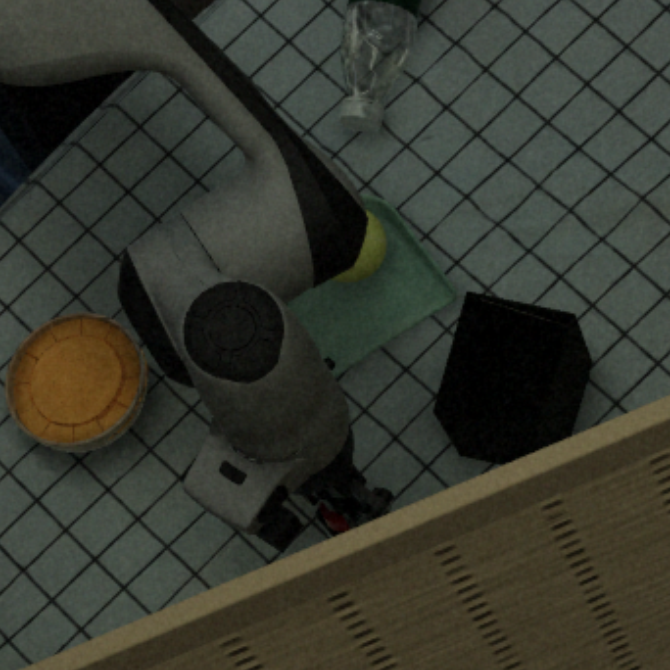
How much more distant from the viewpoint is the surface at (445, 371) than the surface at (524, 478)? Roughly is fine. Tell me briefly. Roughly 97 cm farther from the camera.
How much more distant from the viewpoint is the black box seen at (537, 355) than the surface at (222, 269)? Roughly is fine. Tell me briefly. Roughly 34 cm farther from the camera.
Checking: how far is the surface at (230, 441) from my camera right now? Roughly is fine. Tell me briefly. About 232 cm from the camera.
